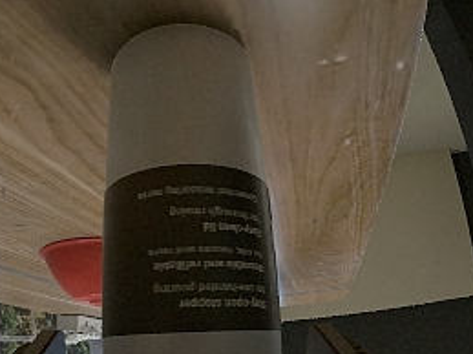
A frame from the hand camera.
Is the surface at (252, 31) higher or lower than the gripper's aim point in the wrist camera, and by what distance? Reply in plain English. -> The gripper's vertical error to the surface at (252, 31), expressed in its own frame, is 4.7 inches up.
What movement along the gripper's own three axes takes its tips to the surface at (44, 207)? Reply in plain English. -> Relative to the jaws and in their own frame, the surface at (44, 207) is 4.5 inches to the left, 1.2 inches up and 7.8 inches forward.
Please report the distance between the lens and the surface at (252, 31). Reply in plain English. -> As far as I can tell, the surface at (252, 31) is 6.4 inches from the camera.
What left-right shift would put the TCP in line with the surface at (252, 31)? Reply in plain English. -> I need to move sideways to line up with the surface at (252, 31), and the move is 1.1 inches to the right.
